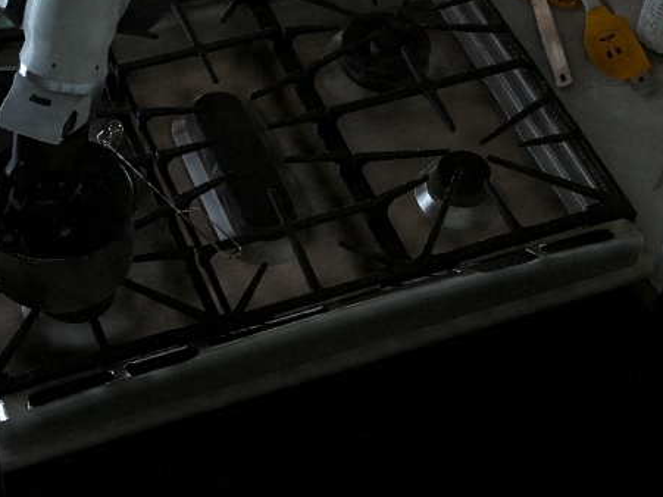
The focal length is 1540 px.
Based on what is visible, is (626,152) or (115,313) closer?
(115,313)

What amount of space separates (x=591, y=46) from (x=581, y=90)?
2.93 inches

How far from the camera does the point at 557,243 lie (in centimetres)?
172.2

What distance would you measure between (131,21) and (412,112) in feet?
1.590

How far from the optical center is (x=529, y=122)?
6.326 feet

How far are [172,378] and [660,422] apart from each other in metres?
0.755

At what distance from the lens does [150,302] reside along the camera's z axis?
1739mm

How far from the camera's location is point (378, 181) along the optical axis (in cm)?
187.5

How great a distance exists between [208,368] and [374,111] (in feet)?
1.648

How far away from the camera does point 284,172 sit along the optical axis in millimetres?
1865

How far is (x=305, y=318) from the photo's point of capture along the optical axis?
1612 millimetres

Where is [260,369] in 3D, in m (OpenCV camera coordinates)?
(-0.074, 0.128, 1.627)

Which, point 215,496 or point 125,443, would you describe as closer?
point 125,443

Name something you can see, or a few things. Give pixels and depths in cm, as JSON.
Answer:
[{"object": "orange spatula", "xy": [624, 46], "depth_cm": 198.3}]

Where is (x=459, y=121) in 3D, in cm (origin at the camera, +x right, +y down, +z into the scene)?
(16.1, -16.0, 194.7)

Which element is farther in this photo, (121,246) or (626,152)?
(626,152)

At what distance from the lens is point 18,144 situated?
154.6 cm

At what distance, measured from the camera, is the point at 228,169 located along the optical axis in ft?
5.989
